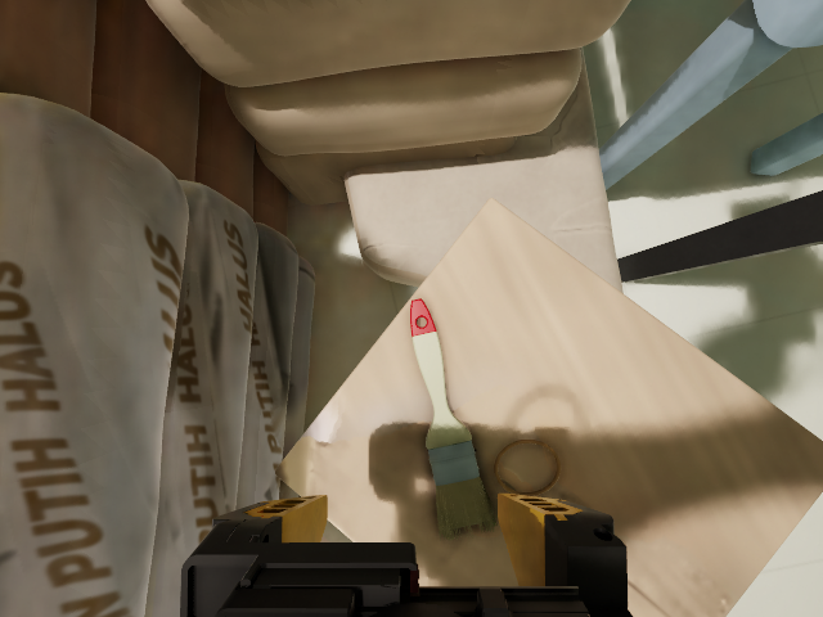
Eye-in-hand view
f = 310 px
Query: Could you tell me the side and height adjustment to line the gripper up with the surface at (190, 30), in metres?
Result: left: 0.161 metres, then up: 0.315 metres
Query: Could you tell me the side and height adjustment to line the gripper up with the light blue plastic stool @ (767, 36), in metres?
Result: right: 0.271 metres, then up: 0.322 metres
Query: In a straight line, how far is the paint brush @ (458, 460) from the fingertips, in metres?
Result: approximately 0.087 metres
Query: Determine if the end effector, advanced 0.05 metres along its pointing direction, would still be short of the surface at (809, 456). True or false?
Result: true
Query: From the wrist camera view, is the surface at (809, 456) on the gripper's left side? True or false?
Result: false
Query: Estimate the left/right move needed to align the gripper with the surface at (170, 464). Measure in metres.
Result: left: 0.192 metres
